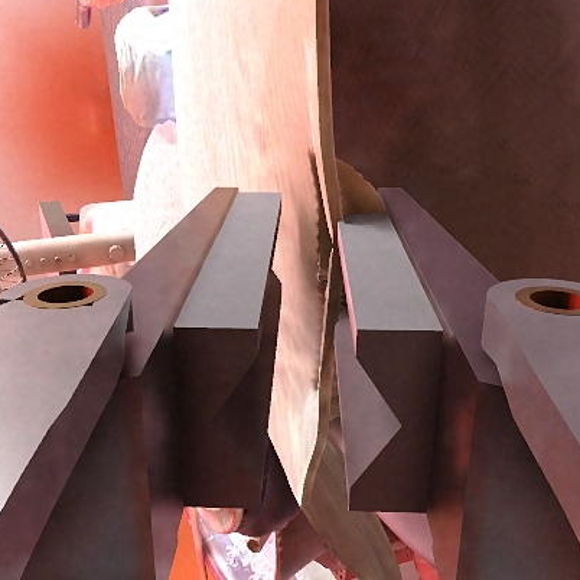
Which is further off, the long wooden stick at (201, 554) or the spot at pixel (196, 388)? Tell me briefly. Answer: The long wooden stick at (201, 554).
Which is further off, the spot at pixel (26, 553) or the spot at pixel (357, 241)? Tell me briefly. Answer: The spot at pixel (357, 241).
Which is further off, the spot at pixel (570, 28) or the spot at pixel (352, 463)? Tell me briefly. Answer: The spot at pixel (570, 28).
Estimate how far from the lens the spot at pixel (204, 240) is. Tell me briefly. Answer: Maybe 84 millimeters.
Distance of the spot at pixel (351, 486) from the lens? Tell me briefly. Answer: Its depth is about 65 millimeters.
